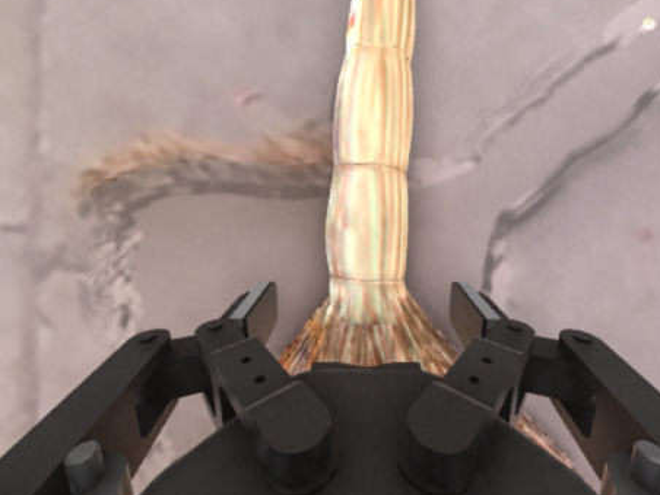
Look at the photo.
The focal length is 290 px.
1. Can you tell if the straw broom at pixel <365, 193> is closer to the camera than the spot at pixel <485, 167>?
yes
2. How far away does the spot at pixel <470, 6> sit from the point where this was shot in cm? Roughly is fine. Say it as you would aloud.
nineteen centimetres
3. Please tell me the depth of the spot at pixel <135, 231> as seen from the camera. Measure in cm. Roughly is fine. Say it as you would aloud.
twenty-one centimetres
4. What's the depth to the spot at pixel <503, 0> in cm? Roughly is fine. Say it as you would aloud.
eighteen centimetres
5. Checking: how far is the spot at pixel <630, 94> from my camera right now in cm? Roughly is fine. Say it as you would aloud.
seventeen centimetres
6. Would you say the spot at pixel <127, 251> lies more than 10 centimetres from where the camera is?
yes
7. Work out how far the straw broom at pixel <365, 193> is from the spot at pixel <503, 0>. Measure in cm. Roughly is fine. Say it as you would aloud.
nineteen centimetres
8. From the camera, how far is the spot at pixel <488, 354> in cm? Roughly is fine. Say it as you would aloud.
eight centimetres
